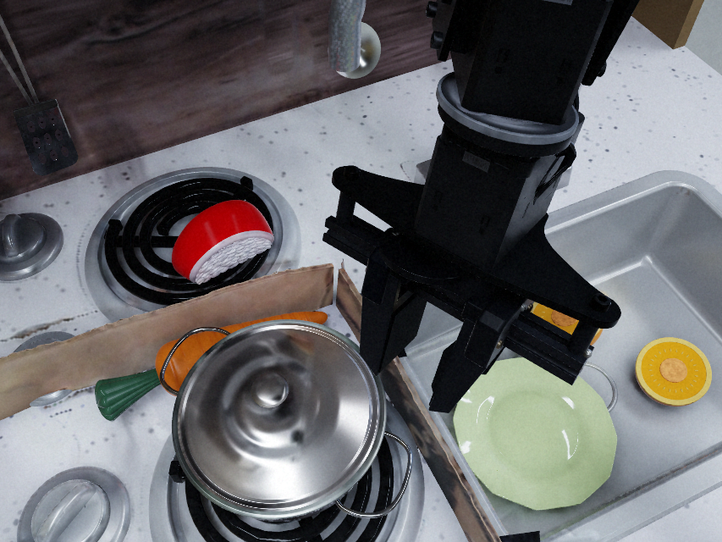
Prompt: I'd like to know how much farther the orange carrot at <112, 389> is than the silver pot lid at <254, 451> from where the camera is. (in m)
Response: Approx. 0.050 m

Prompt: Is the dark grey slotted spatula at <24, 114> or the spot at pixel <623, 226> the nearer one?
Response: The dark grey slotted spatula at <24, 114>

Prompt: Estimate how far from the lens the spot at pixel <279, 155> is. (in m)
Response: Approx. 0.461 m

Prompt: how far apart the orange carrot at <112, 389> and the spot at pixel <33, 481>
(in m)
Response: Approx. 0.059 m

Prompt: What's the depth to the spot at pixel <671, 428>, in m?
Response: Approx. 0.408 m

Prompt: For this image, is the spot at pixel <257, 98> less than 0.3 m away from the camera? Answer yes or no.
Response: No

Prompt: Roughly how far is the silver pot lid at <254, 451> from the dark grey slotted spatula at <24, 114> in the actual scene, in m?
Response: Approx. 0.244 m

